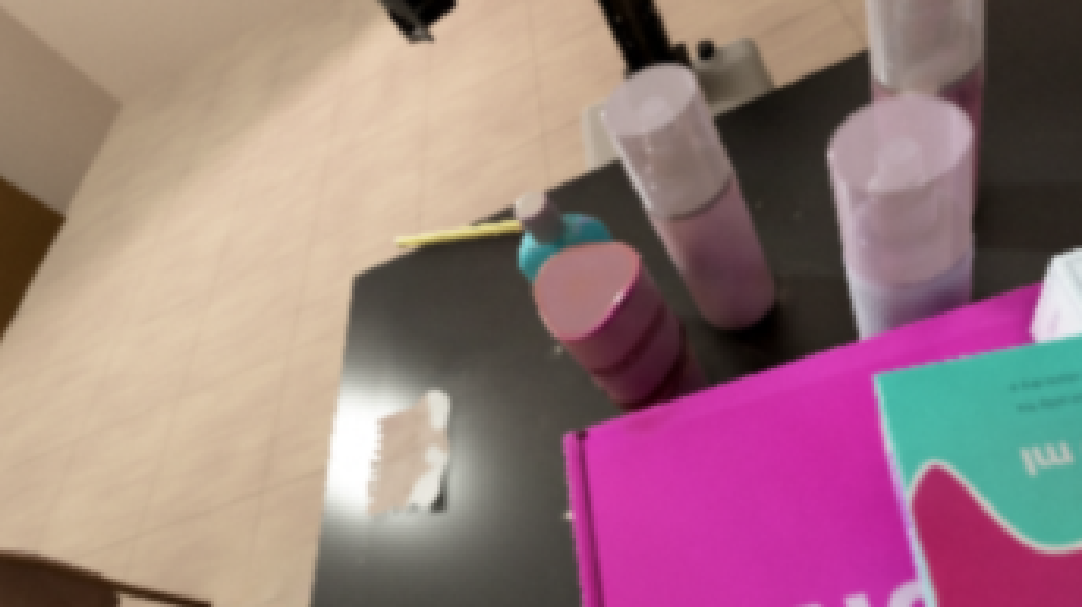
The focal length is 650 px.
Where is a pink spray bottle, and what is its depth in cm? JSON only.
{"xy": [734, 287], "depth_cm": 39.4}
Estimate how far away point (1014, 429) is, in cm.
14.5
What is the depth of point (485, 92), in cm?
232.8
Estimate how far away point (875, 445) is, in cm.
25.2
